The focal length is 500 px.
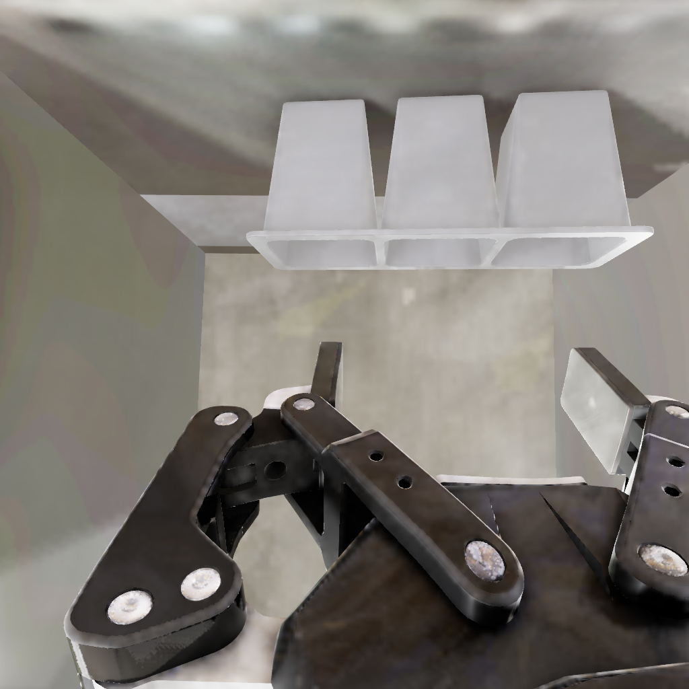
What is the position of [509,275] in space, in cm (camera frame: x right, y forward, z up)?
(13.1, 40.0, 5.5)

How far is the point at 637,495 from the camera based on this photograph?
8.3 cm

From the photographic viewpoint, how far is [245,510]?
117 millimetres

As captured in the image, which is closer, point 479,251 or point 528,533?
point 528,533

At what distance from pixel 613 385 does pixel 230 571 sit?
11.0 cm

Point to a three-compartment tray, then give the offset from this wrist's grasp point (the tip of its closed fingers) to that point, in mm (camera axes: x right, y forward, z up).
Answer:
(554, 174), offset (37, 1, 63)

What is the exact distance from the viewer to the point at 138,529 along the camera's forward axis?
81mm

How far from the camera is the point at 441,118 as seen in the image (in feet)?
0.59

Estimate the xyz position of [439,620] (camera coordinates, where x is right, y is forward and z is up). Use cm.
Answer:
(1.3, 6.8, -3.7)

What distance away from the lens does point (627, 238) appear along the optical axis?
0.17 metres

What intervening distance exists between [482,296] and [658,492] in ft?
1.07

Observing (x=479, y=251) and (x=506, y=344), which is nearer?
(x=479, y=251)

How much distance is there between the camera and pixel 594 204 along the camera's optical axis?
16.8cm

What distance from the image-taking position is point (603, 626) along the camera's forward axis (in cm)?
6.8

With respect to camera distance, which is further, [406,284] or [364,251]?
[406,284]

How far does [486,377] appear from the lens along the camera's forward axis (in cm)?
39.3

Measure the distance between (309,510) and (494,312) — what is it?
1.035 feet

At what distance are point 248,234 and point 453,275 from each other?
25.7cm
